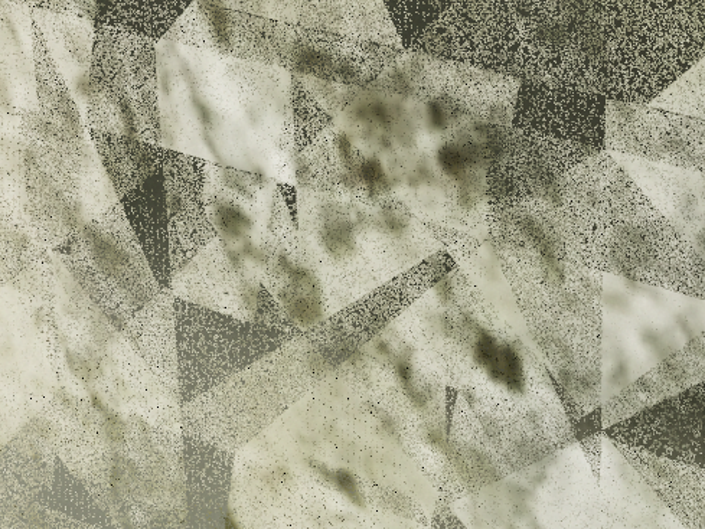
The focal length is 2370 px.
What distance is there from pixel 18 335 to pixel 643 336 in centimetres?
9.7

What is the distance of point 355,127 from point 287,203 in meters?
0.022

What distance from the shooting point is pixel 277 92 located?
0.261 m

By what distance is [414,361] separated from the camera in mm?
262

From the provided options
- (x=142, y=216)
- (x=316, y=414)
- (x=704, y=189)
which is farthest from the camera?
(x=316, y=414)

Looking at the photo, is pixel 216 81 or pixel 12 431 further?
pixel 12 431

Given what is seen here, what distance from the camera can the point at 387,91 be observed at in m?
0.251

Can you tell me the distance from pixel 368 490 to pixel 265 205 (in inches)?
1.39

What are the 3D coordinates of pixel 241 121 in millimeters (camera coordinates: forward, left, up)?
(266, 12, 16)

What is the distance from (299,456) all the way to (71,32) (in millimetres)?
57

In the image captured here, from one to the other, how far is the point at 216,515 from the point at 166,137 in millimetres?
45

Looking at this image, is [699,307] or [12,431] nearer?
[699,307]

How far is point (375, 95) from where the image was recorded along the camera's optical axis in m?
0.252

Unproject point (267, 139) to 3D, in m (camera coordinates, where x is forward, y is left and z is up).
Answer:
(0.264, 0.009, 0.014)

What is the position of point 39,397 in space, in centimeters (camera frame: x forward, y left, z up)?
(30.7, 4.0, -1.7)

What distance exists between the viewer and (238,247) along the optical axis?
0.274m

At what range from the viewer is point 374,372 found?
267 mm

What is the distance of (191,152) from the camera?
0.273 m

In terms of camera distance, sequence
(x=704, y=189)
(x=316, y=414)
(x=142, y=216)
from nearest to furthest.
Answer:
(x=704, y=189) < (x=142, y=216) < (x=316, y=414)

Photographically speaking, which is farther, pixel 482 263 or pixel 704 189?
pixel 482 263

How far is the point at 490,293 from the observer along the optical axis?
25.1 centimetres

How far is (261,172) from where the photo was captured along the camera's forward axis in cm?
26.7

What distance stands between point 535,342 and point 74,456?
0.081 meters
